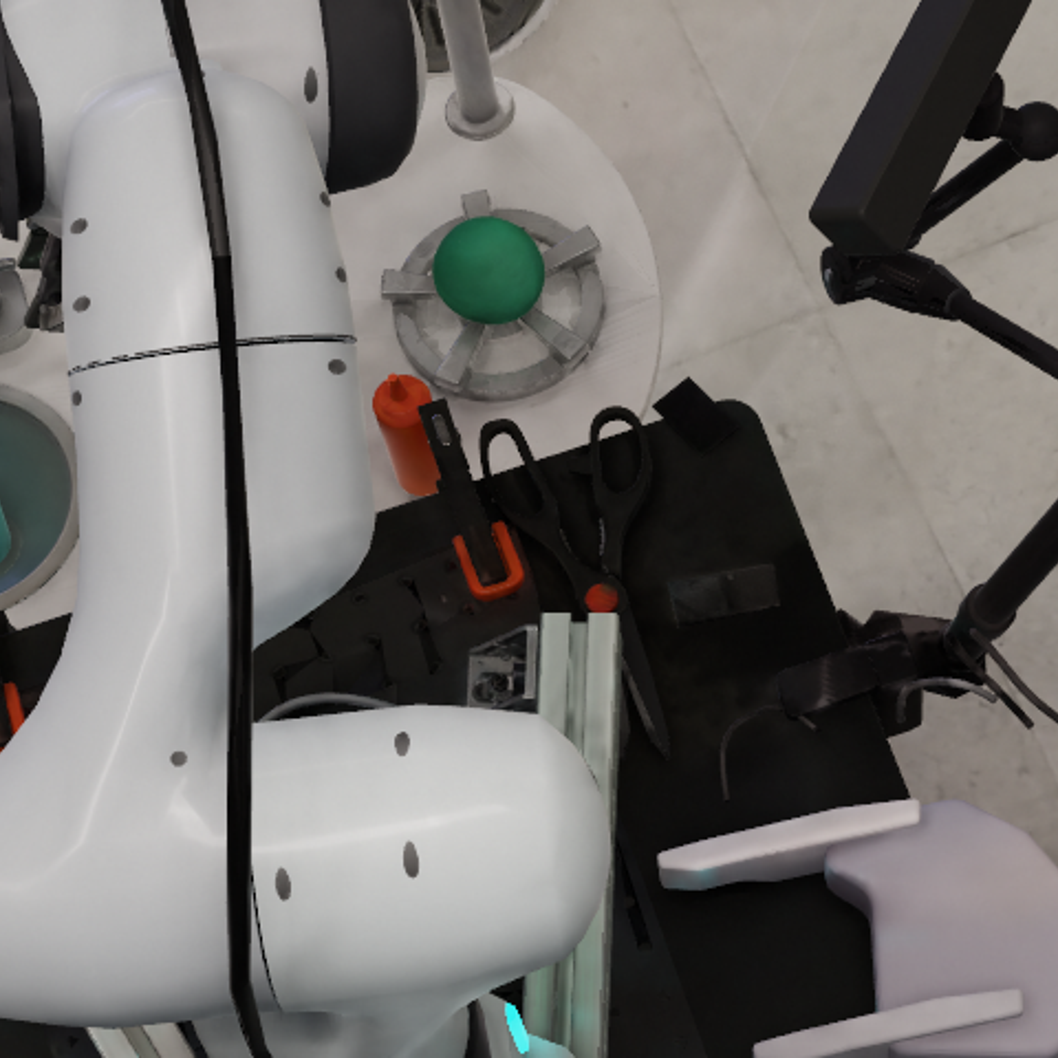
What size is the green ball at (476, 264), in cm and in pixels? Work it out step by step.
Real size ~ 6.8 cm
Edge pixels: (438, 245), (539, 296)
Size in the image = sqrt((539 - 438)**2 + (296 - 245)**2) = 113 px
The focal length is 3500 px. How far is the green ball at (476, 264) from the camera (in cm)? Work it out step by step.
Distance = focal length * real size / size in the image = 3500 * 6.8 / 113 = 210.6 cm
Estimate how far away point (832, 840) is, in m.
1.680
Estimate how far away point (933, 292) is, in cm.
167.2
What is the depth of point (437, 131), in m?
2.231
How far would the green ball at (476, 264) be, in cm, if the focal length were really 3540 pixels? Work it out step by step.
Distance = focal length * real size / size in the image = 3540 * 6.8 / 113 = 213.0 cm
